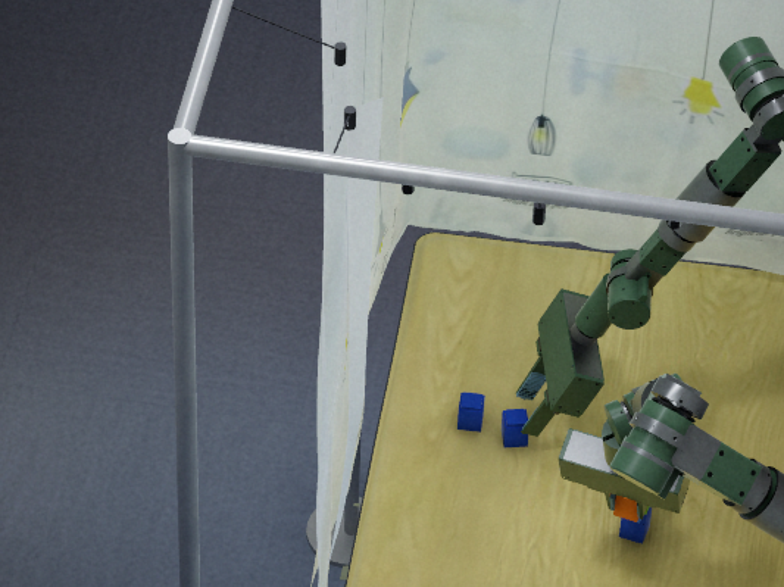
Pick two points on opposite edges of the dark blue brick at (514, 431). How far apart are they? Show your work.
Actual size: about 5.1 cm
Edge pixels: (514, 409), (514, 447)
Apparent size = 447 - 409 = 38 px
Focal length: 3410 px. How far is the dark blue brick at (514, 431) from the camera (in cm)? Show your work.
Depth = focal length * actual size / apparent size = 3410 * 5.1 / 38 = 457.7 cm
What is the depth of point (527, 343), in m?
4.646
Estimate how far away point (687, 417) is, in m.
3.694
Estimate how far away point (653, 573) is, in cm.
437.6
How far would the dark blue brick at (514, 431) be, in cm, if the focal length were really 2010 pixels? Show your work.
Depth = focal length * actual size / apparent size = 2010 * 5.1 / 38 = 269.8 cm
